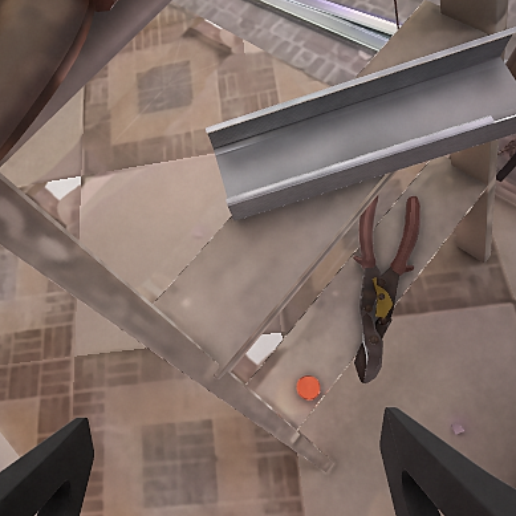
how far r the fingers from the tin snips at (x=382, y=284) -> 0.437 metres
Would the tool's pointing direction hit within 0.011 metres of the spot at (x=267, y=198)? Write 1 for yes and 0 for no. -> 0
Is 0.06 metres more than the distance from the fingertips to the pliers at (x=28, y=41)? Write 1 for yes and 0 for no. -> 0
is the spot at (x=183, y=273) more right than the gripper fingers
Write 1 for yes and 0 for no. -> 0
